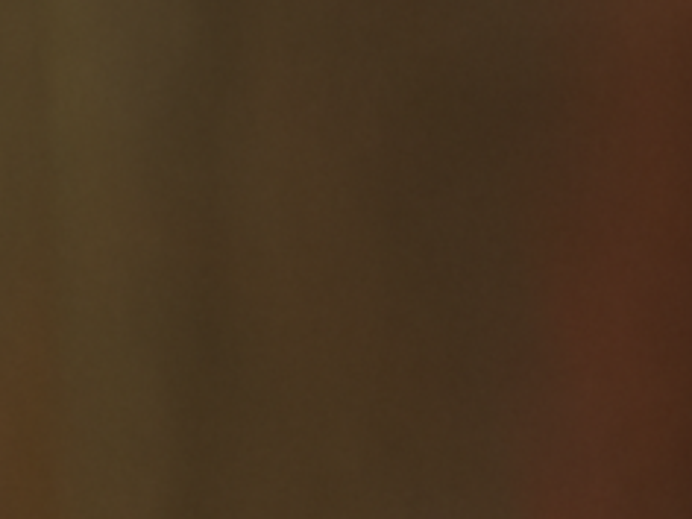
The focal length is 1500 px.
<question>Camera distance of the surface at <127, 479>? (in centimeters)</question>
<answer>2.8</answer>
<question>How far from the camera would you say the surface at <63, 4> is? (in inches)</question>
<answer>1.0</answer>
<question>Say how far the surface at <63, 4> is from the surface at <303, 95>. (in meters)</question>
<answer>0.005</answer>
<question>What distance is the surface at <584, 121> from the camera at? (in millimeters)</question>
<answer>24</answer>
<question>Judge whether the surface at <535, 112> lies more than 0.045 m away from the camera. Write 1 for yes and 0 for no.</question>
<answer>0</answer>
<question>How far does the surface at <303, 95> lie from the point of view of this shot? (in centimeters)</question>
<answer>2.5</answer>
